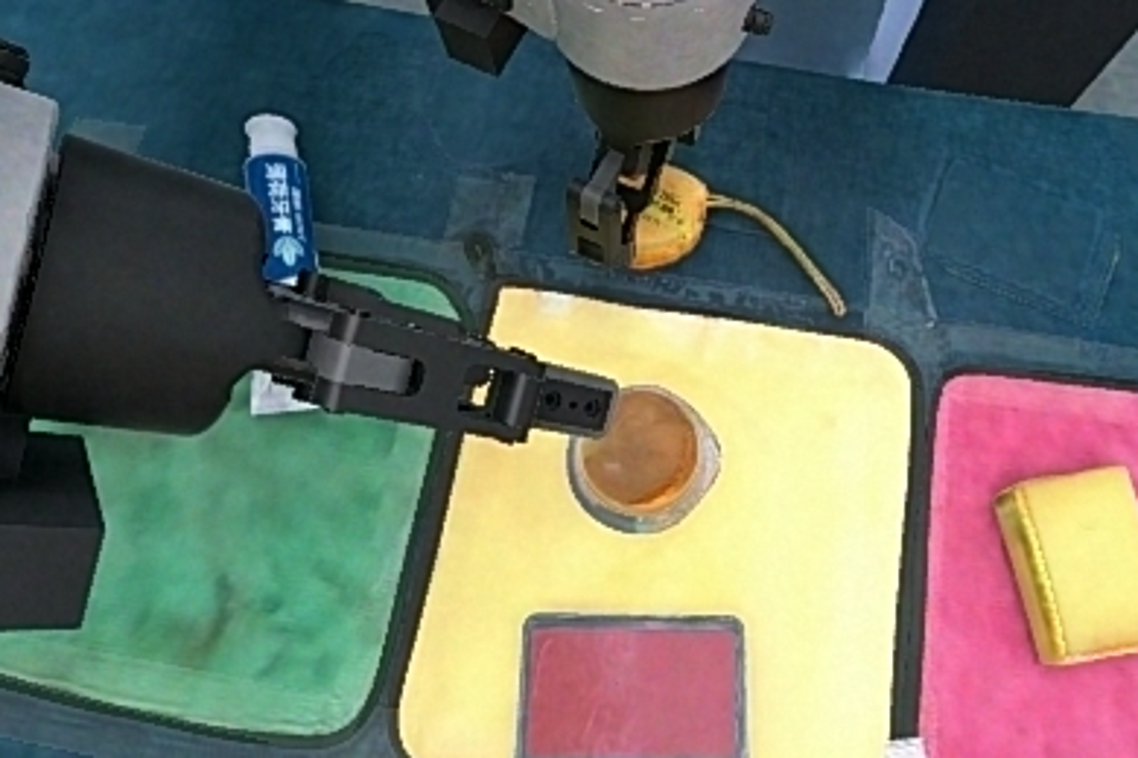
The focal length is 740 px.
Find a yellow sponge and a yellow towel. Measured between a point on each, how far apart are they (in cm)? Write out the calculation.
Yellow sponge: at (1081, 567), depth ≈ 41.2 cm
Yellow towel: at (792, 392), depth ≈ 47.2 cm
Offset in the image plane ≈ 17.8 cm
Depth offset = 47.2 − 41.2 = 6.0 cm
Straight-line distance = √(offset in the image plane² + depth offset²) = √(17.8² + 6.0²) = 18.8 cm
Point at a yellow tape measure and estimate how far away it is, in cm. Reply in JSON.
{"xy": [672, 223], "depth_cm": 47.5}
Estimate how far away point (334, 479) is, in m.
0.455
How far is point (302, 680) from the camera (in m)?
0.425
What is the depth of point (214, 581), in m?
0.439
